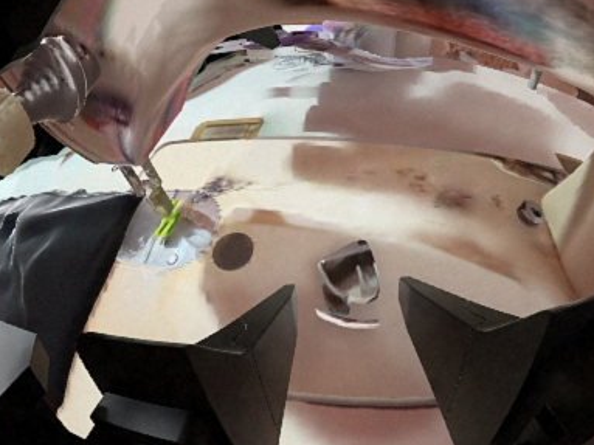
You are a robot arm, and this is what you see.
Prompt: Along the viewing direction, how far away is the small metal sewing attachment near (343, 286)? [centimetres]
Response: 12.9 centimeters.

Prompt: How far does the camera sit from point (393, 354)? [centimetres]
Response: 11.3 centimeters.

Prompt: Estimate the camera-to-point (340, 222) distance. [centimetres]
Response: 16.1 centimeters.

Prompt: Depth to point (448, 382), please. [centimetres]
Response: 5.9 centimeters.

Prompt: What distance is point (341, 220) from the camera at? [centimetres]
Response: 16.2 centimeters.

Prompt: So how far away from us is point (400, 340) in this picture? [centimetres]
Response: 11.6 centimeters.

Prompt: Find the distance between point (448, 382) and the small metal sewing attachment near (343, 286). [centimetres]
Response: 7.4 centimeters.

